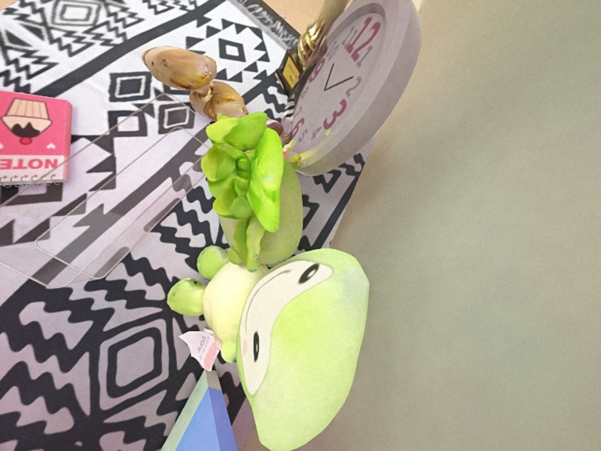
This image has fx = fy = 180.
Camera distance of the clear plastic sheet near <166, 140>? Use a full sentence. -> The clear plastic sheet near <166, 140> sits 12.1 inches from the camera.
Quick one: how much further out is the green cabbage plush near <270, 227> than the green plush toy near <302, 375>? Use a full sentence. -> The additional distance from the camera to the green cabbage plush near <270, 227>, beyond the green plush toy near <302, 375>, is 1.7 inches.
What's the range from the camera to the round clock near <345, 111>? Use a full sentence. -> The distance from the camera to the round clock near <345, 111> is 8.9 inches.
How far is pixel <282, 264> from where the picture was taken? Use a full sentence. -> From the viewpoint of this photo, pixel <282, 264> is 8.6 inches away.
between the glossy tan lumpy figurine near <193, 73> and pixel <264, 116> which is further from camera
Use a full sentence. -> Between the glossy tan lumpy figurine near <193, 73> and pixel <264, 116>, the object deeper in the scene is the glossy tan lumpy figurine near <193, 73>.
